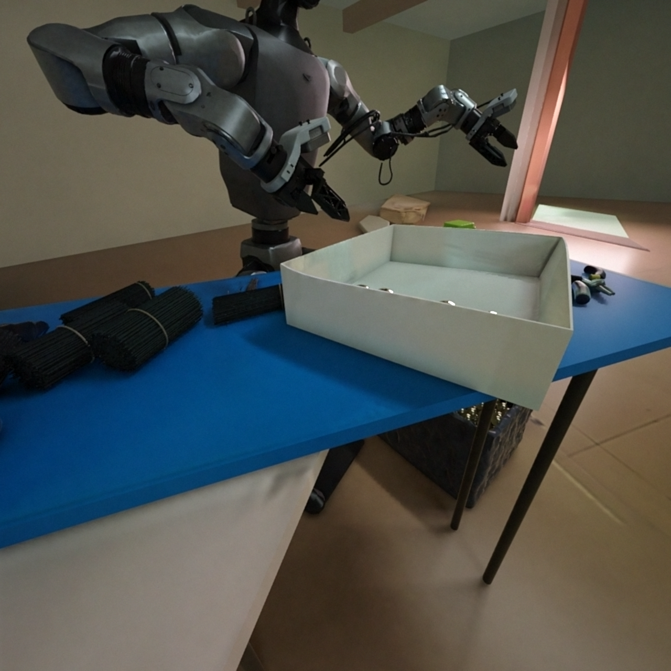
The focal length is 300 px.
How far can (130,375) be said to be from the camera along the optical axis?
30.1cm

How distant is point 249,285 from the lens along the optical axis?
0.48m

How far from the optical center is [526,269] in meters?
0.46

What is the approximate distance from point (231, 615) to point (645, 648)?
99.0 centimetres

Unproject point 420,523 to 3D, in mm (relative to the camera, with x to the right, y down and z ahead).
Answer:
(242, 536, 864)

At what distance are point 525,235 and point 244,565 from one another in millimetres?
522

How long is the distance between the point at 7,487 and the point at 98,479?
60mm

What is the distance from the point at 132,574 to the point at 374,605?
0.77 m

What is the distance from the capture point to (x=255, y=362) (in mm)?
311

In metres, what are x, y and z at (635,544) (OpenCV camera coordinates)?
(0.785, 0.549, 0.794)

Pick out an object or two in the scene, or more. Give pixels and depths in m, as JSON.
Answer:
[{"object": "black handled pliers", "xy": [597, 282], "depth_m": 0.403}, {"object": "white tray", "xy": [426, 338], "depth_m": 0.264}]

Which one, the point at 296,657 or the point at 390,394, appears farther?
the point at 296,657

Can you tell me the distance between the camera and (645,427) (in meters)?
1.11

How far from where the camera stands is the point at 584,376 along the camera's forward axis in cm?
40.9

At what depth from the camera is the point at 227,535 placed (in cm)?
18.5

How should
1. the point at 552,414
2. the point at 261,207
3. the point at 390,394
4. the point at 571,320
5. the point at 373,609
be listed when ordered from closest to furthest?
the point at 571,320 → the point at 390,394 → the point at 261,207 → the point at 373,609 → the point at 552,414

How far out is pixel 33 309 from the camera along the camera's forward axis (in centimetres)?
45.6

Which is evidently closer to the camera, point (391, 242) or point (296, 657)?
point (391, 242)
